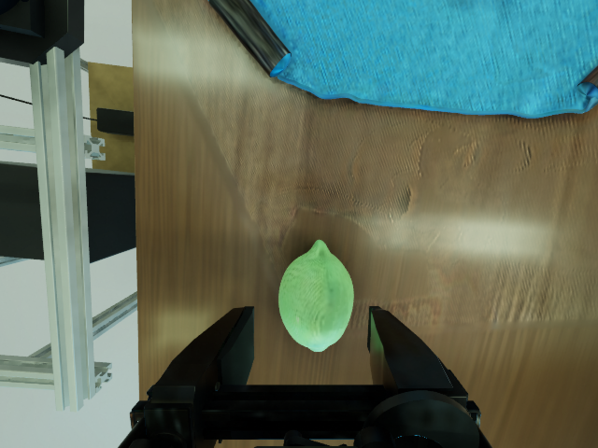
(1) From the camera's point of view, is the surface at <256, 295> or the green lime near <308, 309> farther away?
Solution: the surface at <256, 295>
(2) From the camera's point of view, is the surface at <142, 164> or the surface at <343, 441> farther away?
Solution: the surface at <343, 441>
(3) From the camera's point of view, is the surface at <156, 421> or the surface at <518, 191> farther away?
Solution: the surface at <518, 191>
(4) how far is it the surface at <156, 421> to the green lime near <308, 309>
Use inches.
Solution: 2.7 inches
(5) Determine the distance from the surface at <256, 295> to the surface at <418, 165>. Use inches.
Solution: 5.4 inches
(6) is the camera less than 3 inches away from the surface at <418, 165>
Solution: no
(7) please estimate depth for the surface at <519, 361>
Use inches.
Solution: 6.3 inches
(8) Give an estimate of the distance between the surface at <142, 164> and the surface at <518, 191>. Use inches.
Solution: 9.6 inches
